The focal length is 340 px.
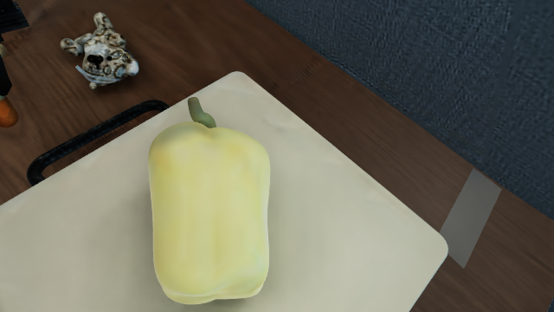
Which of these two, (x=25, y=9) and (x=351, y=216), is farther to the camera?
(x=25, y=9)

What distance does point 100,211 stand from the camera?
14.8 cm

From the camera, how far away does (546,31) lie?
22.6cm

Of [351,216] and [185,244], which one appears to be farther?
[351,216]

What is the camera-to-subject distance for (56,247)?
5.42 inches

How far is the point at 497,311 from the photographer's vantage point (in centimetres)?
24.5

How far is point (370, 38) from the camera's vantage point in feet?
1.06

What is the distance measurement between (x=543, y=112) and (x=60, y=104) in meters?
0.39

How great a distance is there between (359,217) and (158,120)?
0.365ft

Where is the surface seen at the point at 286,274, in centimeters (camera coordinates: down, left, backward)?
(4.9, -0.4, -14.1)

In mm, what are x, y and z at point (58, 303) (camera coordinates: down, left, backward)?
(54, 80, -127)

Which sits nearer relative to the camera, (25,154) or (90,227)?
(90,227)

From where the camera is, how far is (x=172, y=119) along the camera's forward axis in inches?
7.05

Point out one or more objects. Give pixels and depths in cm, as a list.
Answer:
- yellow bell pepper (192, 204): 10.8 cm
- drawer handle (124, 117): 25.5 cm
- spotted plush toy (99, 45): 30.1 cm

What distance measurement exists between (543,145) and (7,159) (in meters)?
0.42

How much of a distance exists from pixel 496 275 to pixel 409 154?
0.12m

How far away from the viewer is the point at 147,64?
33.9 centimetres

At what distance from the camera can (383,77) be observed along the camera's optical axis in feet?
1.11
